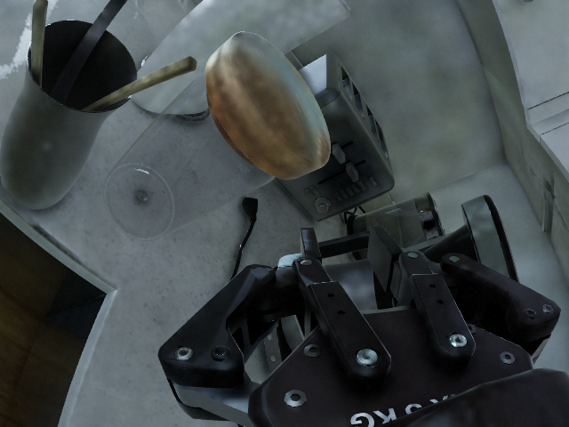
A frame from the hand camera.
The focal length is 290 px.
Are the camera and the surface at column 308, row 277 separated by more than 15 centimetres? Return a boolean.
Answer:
false
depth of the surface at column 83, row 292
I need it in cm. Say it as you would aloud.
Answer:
thirty-six centimetres
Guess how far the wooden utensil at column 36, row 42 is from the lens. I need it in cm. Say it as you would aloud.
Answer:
nine centimetres
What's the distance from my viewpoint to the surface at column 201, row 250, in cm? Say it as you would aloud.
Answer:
thirty-seven centimetres
